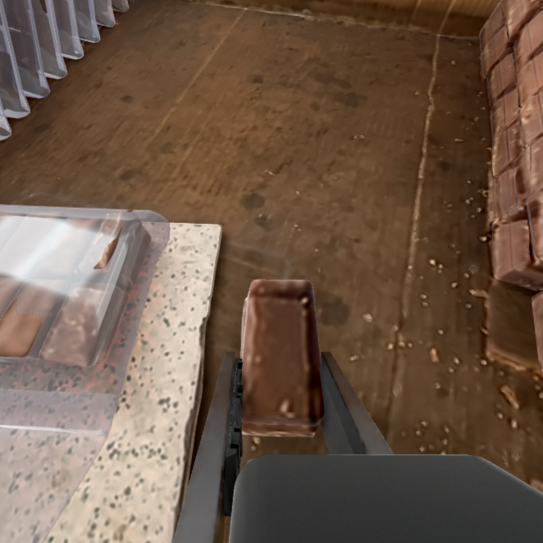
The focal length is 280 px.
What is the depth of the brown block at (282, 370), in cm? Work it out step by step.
Real size ≈ 6.1 cm
Edge pixels: (281, 279), (283, 436)
Apparent size = √((283 − 281)² + (436 − 279)²) = 157 px
Distance = focal length × real size / apparent size = 280 × 6.1 / 157 = 10.9 cm
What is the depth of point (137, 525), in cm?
14.2
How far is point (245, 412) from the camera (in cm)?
9.4
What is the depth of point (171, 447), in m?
0.158
